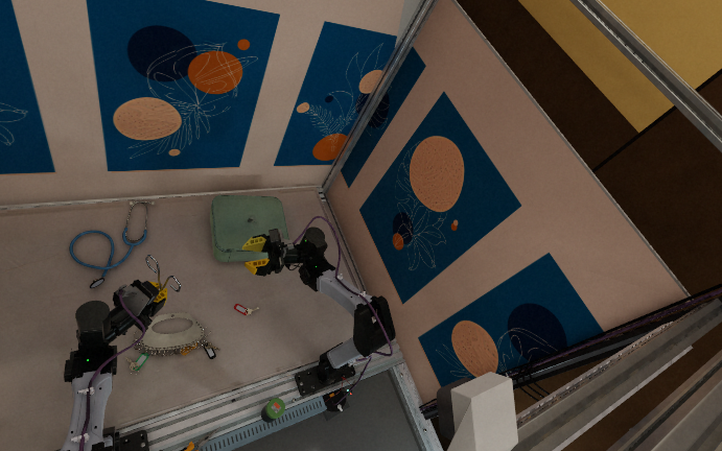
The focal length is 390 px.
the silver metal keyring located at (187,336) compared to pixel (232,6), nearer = pixel (232,6)
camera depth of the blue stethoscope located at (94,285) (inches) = 45.2
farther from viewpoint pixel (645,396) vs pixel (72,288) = pixel (72,288)
